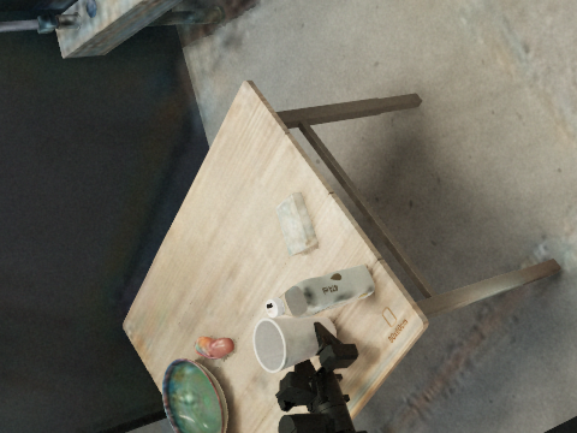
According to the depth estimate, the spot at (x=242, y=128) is seven feet from the camera.
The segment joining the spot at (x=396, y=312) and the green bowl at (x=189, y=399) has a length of two feet.
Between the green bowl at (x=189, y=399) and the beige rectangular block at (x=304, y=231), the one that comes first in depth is the beige rectangular block.
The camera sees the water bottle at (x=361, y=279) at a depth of six feet.
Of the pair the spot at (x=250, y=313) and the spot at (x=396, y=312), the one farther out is the spot at (x=250, y=313).
